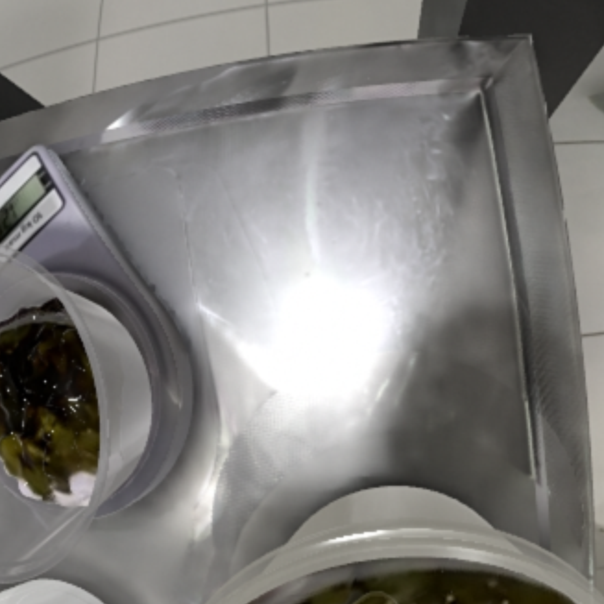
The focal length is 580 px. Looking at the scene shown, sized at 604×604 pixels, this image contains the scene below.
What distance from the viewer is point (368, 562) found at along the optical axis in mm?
192

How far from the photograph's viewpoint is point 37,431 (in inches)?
11.71

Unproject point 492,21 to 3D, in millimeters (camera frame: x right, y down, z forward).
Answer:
(146, -230, 418)

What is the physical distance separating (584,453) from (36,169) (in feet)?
1.306

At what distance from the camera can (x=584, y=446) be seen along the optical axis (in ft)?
1.033

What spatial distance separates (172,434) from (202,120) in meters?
0.200

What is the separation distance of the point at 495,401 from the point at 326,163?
0.181 m

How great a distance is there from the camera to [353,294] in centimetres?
35.0

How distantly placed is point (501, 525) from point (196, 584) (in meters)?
0.201

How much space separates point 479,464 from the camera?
33.2 cm

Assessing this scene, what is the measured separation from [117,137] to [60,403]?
18.4cm

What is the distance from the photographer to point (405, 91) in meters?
0.354

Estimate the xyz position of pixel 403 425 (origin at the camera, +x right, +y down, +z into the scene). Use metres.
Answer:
(0.060, 0.074, 0.340)

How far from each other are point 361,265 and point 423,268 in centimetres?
3.8

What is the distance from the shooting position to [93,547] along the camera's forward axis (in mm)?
359

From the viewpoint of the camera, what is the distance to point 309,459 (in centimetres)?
34.6

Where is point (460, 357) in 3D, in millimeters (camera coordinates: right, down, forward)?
(95, 33, 339)

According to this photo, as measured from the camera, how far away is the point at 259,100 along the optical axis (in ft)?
1.179
